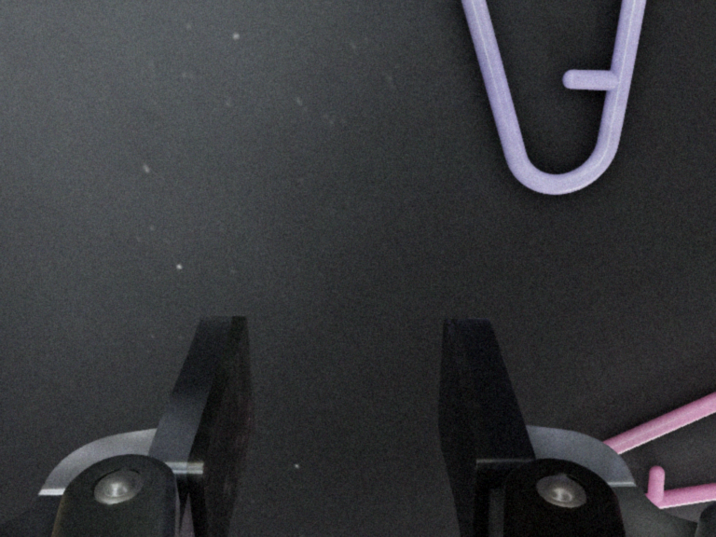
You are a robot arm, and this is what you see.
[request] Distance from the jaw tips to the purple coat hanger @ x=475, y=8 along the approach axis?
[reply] 4.8 inches
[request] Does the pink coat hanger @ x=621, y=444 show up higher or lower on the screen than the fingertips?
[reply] lower
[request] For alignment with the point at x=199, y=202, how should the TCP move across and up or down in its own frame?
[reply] 2.1 inches to the left and 0.6 inches down
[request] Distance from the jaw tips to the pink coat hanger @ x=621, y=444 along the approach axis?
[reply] 4.9 inches
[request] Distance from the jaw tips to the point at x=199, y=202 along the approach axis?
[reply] 4.9 inches
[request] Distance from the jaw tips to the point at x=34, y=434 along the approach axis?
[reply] 4.8 inches
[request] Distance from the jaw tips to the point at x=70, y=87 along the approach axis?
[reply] 4.8 inches
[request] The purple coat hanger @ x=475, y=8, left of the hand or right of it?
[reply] right
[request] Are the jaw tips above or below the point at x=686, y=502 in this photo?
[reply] above
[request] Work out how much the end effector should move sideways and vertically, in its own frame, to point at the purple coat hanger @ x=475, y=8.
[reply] 1.4 inches to the right and 1.9 inches up
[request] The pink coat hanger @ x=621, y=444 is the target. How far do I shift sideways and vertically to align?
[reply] 4.2 inches to the right and 4.6 inches down
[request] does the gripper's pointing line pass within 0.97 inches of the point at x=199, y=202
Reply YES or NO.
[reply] NO
